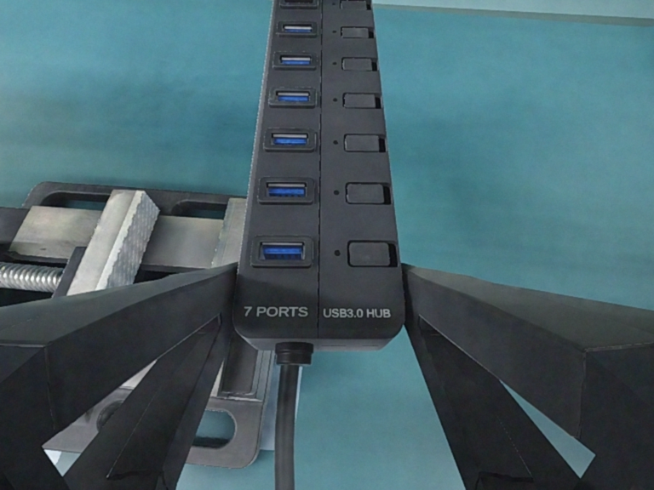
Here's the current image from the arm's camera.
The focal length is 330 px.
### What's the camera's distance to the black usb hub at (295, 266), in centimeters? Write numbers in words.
Nine centimetres.

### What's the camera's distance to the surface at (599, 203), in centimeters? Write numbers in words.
Twenty-five centimetres.

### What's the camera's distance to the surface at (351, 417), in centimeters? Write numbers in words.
Nineteen centimetres.

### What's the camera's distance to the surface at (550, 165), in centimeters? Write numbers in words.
Twenty-seven centimetres.

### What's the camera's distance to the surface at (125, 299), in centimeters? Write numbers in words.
Five centimetres.

